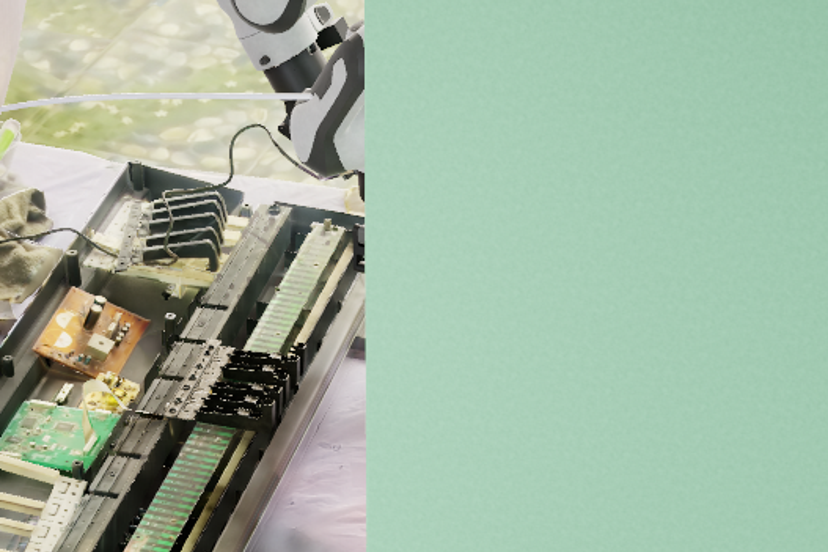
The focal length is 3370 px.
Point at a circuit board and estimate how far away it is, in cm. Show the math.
Location: (87, 343)
Endpoints: (53, 314), (126, 359)
Size in pixels = sqrt((126 - 53)^2 + (359 - 314)^2) = 86 px
Real size: about 10.6 cm
Distance from the camera = focal length * real size / size in pixels = 3370 * 10.6 / 86 = 415.4 cm
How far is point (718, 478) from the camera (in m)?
2.226
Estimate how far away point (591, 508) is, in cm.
226.8
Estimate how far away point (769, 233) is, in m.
2.111
